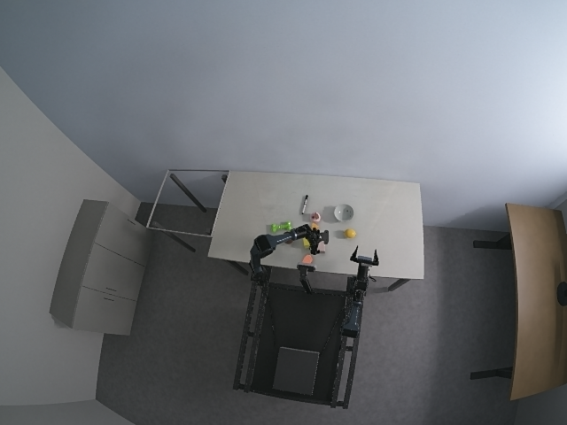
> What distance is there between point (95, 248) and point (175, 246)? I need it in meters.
0.94 meters.
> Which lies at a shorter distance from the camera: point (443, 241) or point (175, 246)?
Point (443, 241).
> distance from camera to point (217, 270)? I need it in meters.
2.47 meters.
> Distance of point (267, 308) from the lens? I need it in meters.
1.55 meters.
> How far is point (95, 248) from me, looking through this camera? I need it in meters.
1.86 meters.
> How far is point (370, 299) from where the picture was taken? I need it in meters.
2.13 meters.
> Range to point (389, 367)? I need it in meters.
1.84 meters.
